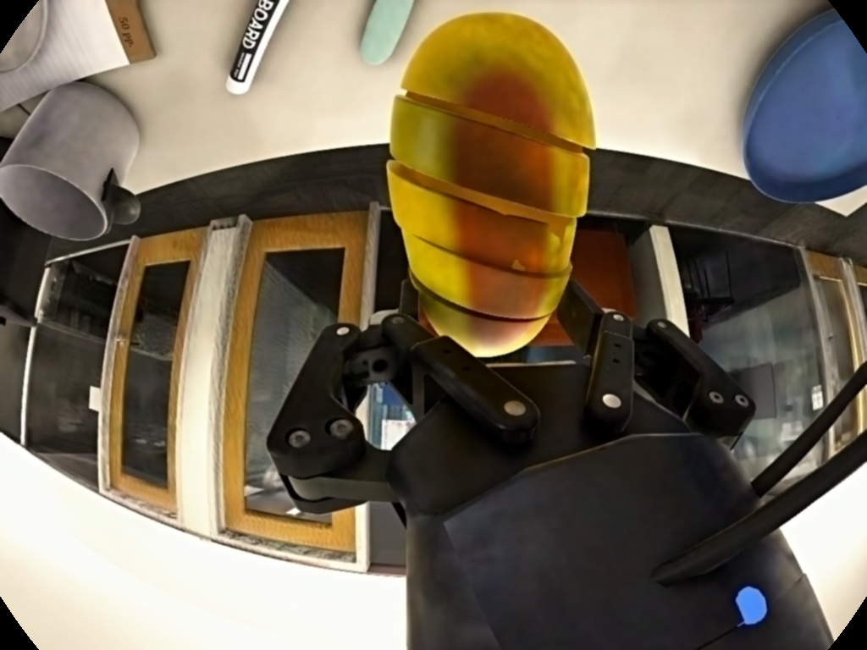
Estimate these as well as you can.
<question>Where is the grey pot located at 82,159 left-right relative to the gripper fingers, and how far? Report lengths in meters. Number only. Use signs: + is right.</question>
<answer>-0.266</answer>
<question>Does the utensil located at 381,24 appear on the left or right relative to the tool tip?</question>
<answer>left</answer>
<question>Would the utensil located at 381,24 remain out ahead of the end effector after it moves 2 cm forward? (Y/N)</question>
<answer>Y</answer>
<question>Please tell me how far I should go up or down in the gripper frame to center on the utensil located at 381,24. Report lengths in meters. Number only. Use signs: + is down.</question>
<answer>-0.143</answer>
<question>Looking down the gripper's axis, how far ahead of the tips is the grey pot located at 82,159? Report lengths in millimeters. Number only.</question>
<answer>24</answer>
